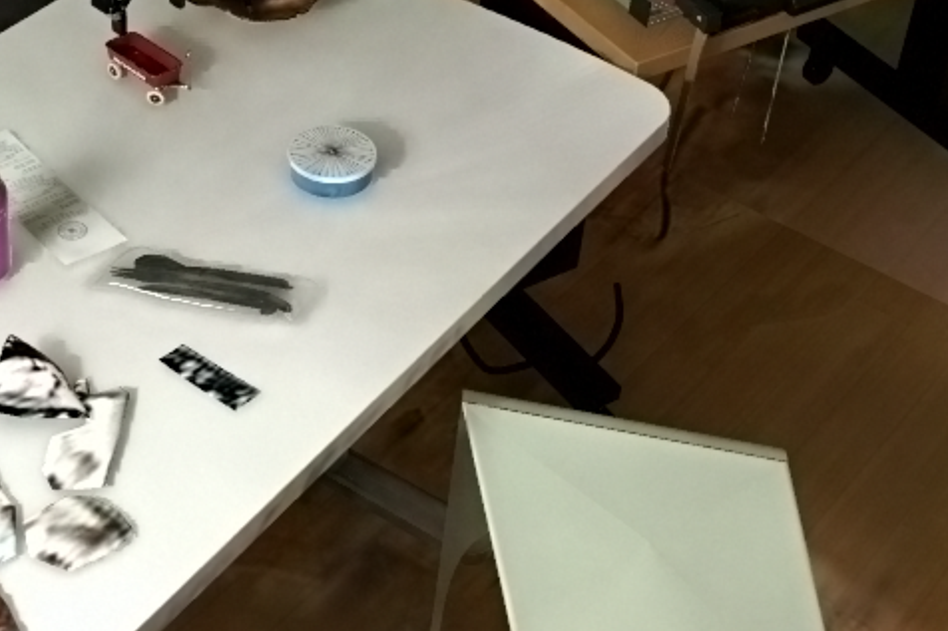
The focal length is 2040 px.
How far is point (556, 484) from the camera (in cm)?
221.6
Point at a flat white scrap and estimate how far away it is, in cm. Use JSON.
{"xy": [100, 436], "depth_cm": 199.5}
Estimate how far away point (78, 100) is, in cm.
246.4
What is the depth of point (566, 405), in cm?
316.8
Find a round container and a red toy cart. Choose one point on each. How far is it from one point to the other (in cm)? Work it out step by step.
Round container: pixel (339, 150), depth ≈ 237.4 cm
Red toy cart: pixel (142, 64), depth ≈ 249.7 cm
Gap in the image plane ≈ 27.1 cm
Depth gap = 249.7 − 237.4 = 12.3 cm
Distance = √(gap in the image plane² + depth gap²) = √(27.1² + 12.3²) = 29.8 cm
